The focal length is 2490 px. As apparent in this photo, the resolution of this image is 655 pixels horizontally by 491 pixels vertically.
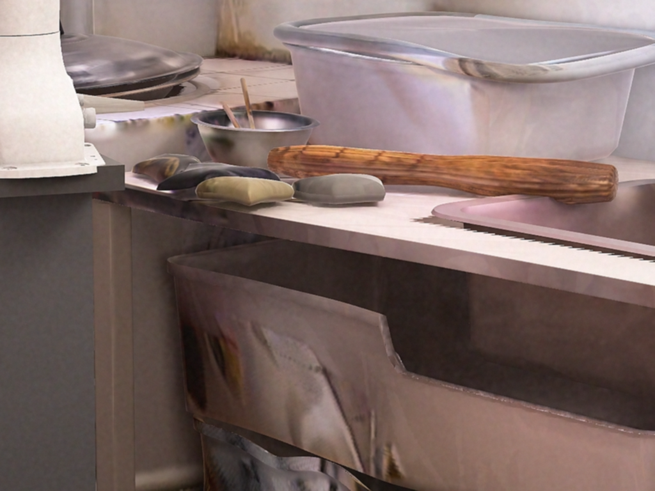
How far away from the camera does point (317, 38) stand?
3211mm

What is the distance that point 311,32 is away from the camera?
3226 mm

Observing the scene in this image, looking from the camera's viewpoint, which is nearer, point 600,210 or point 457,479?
point 457,479

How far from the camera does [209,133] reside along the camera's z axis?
3139 millimetres

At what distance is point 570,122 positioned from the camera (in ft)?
10.284

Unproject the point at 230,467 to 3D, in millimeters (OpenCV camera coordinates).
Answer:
(-123, 281, 3148)

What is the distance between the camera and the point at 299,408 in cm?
305.3

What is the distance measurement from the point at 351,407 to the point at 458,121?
392mm

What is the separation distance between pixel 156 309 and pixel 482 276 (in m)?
0.587

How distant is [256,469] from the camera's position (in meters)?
3.098

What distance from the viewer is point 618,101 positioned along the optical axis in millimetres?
3185

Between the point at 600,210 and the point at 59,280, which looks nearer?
the point at 59,280

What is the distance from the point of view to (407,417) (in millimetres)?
2866

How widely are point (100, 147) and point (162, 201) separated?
174 millimetres

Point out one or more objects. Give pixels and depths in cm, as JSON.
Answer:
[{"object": "domed metal lid", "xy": [110, 65], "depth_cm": 334.0}, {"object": "long brown cylinder", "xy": [488, 172], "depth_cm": 297.5}]

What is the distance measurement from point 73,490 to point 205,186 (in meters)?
0.398

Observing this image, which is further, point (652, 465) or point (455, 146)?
point (455, 146)

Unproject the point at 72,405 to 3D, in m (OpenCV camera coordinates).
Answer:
(-0.285, 0.179, 2.782)
